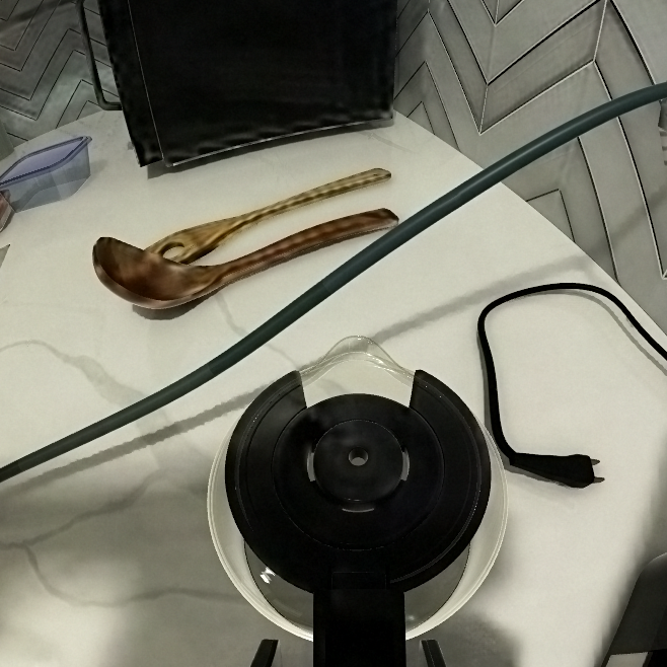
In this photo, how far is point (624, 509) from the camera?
0.200m

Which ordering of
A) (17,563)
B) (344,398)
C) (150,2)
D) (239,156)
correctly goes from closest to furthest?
(344,398), (17,563), (150,2), (239,156)

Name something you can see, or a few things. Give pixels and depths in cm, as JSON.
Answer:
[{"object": "dark wooden ladle", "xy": [160, 283], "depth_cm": 34.0}, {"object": "glass coffee carafe", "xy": [334, 476], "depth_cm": 13.1}]

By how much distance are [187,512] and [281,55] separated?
51.7 cm

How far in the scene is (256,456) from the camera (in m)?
0.142

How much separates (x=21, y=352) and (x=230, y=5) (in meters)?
0.440

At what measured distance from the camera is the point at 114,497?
22.4 cm

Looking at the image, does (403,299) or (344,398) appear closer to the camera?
(344,398)

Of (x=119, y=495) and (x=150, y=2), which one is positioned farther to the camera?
(x=150, y=2)

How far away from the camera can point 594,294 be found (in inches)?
13.00

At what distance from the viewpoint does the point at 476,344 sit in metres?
0.295

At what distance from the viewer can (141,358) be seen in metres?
0.300

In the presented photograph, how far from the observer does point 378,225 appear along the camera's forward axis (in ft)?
1.271

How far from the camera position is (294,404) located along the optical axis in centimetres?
15.6

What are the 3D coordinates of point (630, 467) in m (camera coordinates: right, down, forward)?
(0.197, 0.086, 0.218)

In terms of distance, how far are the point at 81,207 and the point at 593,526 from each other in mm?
650

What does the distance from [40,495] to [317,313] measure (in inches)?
9.75

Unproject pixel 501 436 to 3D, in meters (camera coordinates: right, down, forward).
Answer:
(0.095, 0.058, 0.218)
